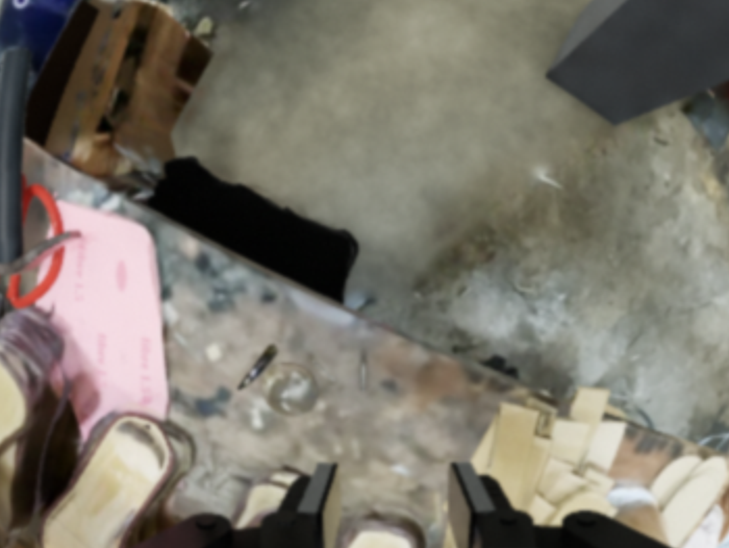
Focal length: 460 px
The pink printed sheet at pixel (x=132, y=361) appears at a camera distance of 295 millimetres.
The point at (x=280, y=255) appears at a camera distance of 609 millimetres.
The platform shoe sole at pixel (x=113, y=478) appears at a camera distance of 258 millimetres.
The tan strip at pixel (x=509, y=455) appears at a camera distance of 244 millimetres.
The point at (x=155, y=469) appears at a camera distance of 255 millimetres.
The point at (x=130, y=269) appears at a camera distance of 286 millimetres.
